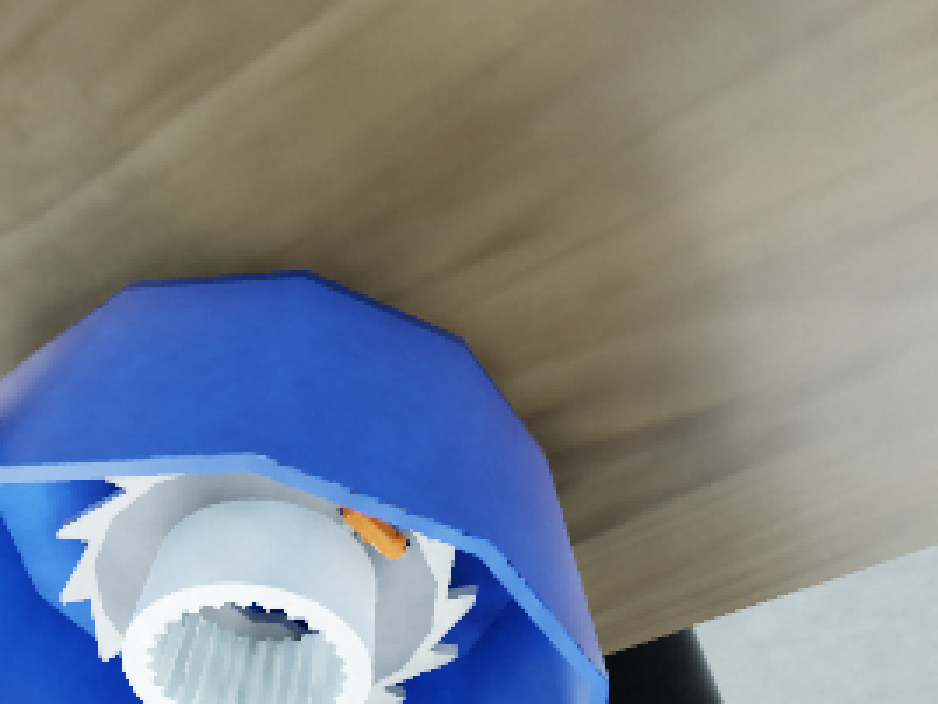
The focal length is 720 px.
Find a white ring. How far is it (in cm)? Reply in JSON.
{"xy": [190, 691], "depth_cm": 21.0}
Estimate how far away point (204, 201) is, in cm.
18.9
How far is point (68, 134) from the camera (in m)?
0.182
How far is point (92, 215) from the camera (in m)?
0.192
